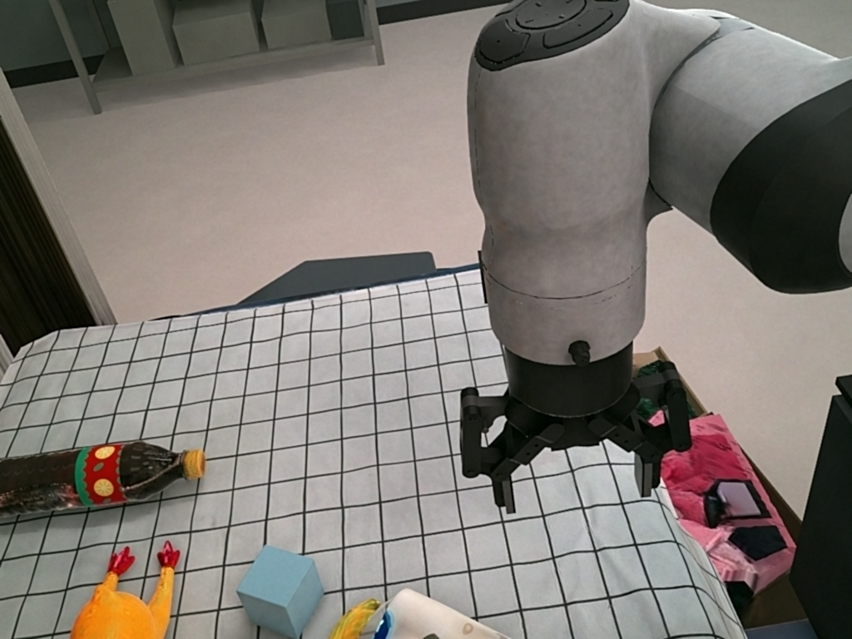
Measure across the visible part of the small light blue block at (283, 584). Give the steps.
Actual size ≈ 7.3 cm
Edges: (260, 626), (300, 555)
Size in pixels = sqrt((300 - 260)^2 + (626 - 555)^2) = 81 px
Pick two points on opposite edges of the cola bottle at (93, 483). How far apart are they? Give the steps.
Actual size ≈ 6.0 cm
Edges: (89, 446), (96, 505)
Size in pixels = sqrt((96 - 89)^2 + (505 - 446)^2) = 59 px
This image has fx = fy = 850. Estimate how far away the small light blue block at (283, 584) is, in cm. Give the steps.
Distance from the camera = focal length * actual size / size in pixels = 850 * 7.3 / 81 = 76.6 cm
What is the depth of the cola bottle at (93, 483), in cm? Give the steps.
Distance from the camera = focal length * actual size / size in pixels = 850 * 6.0 / 59 = 86.4 cm
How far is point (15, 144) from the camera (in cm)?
155.3
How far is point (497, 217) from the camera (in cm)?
41.6
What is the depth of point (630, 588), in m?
0.73
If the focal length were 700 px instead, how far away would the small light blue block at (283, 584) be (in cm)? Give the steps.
Distance from the camera = focal length * actual size / size in pixels = 700 * 7.3 / 81 = 63.1 cm
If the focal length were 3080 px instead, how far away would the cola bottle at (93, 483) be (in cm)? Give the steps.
Distance from the camera = focal length * actual size / size in pixels = 3080 * 6.0 / 59 = 313.2 cm
